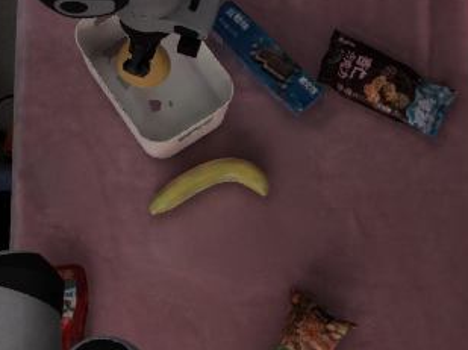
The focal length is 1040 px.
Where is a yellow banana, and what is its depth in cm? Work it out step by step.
Pixel: (232, 171)
Edges: (159, 191), (264, 173)
Apparent size = √((264 - 159)² + (191 - 173)²) = 107 px
True size ≈ 16.2 cm
Depth = focal length · true size / apparent size = 1040 · 16.2 / 107 = 157.5 cm
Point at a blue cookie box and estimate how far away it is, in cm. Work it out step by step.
Pixel: (283, 68)
Edges: (250, 73), (276, 45)
Apparent size = √((276 - 250)² + (73 - 45)²) = 38 px
True size ≈ 6.1 cm
Depth = focal length · true size / apparent size = 1040 · 6.1 / 38 = 166.9 cm
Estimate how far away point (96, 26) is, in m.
1.610
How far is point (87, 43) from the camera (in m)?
1.626
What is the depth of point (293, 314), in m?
1.500
